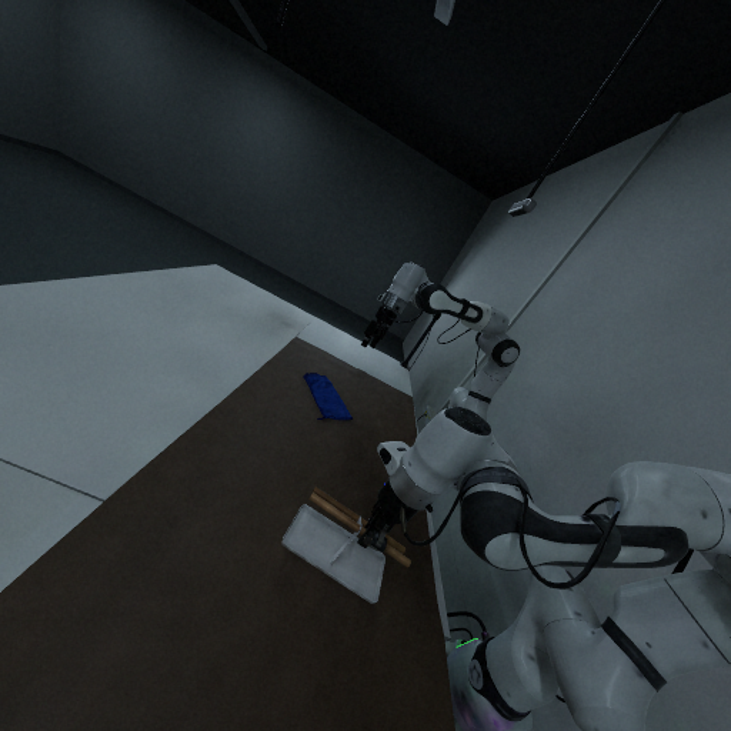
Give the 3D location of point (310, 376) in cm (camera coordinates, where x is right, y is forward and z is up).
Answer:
(-25.8, 125.6, -5.0)

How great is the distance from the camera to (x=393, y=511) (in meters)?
0.46

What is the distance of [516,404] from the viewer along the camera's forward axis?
64.20 inches

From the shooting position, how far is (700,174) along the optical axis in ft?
4.09

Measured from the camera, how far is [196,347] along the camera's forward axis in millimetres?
1060

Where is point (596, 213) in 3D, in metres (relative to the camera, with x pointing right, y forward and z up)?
(1.520, 1.763, 1.002)

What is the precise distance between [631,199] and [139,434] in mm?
2585

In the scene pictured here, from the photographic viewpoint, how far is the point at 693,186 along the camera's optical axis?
4.109 ft

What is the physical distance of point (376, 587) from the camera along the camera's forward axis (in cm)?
59.5

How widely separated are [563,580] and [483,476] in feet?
1.42

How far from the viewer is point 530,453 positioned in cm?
137.0

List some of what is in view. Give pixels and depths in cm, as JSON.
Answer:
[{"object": "white stand", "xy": [321, 536], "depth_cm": 63.1}, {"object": "blue towel", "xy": [323, 389], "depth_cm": 124.2}]

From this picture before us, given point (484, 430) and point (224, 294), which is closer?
point (484, 430)

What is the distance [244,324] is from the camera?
139.5 cm

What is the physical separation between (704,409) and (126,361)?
1.84 meters

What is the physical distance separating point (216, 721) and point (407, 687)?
347 millimetres

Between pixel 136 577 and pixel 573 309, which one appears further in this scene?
pixel 573 309
